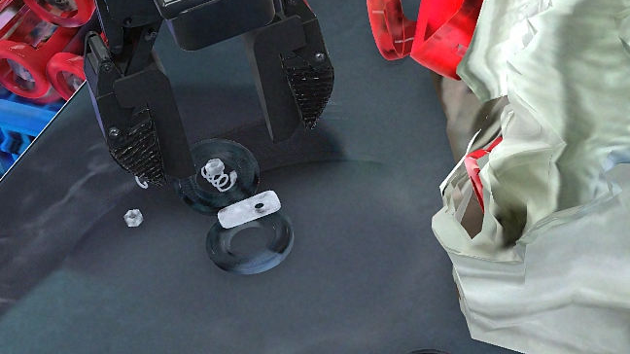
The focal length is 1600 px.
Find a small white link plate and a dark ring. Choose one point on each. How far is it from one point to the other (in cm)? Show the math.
Small white link plate: at (228, 215), depth ≈ 86.7 cm
Dark ring: at (249, 166), depth ≈ 89.3 cm
Difference across the image ≈ 2.7 cm
Depth difference = 89.3 − 86.7 = 2.6 cm
Distance = √(difference across the image² + depth difference²) = √(2.7² + 2.6²) = 3.7 cm
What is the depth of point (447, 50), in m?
0.837
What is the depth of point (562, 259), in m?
0.697
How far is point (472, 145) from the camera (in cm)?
86.3
